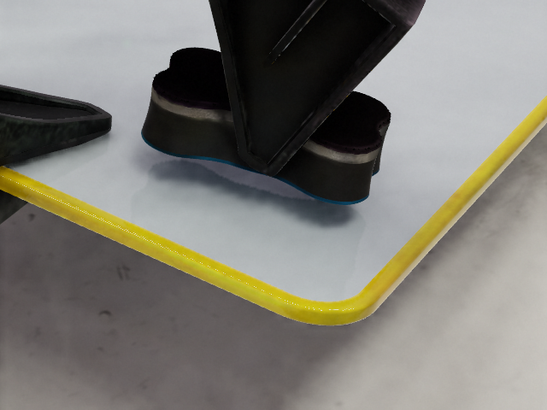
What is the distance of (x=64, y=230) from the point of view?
2.006ft

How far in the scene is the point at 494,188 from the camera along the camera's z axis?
2.062 ft

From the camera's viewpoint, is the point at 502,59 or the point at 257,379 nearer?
the point at 257,379

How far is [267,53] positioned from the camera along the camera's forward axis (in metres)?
0.471

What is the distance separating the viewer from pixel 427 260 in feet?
1.982

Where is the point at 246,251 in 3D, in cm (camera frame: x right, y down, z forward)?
(-0.8, 1.4, 47.9)

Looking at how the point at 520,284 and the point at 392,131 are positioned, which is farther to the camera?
the point at 520,284

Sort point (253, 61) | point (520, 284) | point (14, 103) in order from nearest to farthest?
point (253, 61) < point (14, 103) < point (520, 284)

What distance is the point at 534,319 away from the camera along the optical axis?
1.922 feet

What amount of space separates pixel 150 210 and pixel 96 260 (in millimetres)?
118

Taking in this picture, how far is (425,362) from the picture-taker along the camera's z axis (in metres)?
0.573

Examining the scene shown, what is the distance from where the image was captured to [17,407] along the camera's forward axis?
558 millimetres

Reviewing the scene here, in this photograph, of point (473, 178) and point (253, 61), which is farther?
point (473, 178)

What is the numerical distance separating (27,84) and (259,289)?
0.427 ft

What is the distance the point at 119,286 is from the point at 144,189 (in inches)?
4.03

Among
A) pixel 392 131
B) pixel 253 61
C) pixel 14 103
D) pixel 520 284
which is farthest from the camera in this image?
pixel 520 284

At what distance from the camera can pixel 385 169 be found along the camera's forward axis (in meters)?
0.536

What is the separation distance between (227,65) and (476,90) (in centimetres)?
15.3

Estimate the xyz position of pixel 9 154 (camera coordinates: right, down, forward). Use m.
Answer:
(-0.080, -0.015, 0.491)

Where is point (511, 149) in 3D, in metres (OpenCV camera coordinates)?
(0.083, -0.019, 0.561)

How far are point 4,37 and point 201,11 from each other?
3.25 inches

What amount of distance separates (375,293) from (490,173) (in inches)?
3.65

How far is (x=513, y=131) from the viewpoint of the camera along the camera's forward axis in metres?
0.575
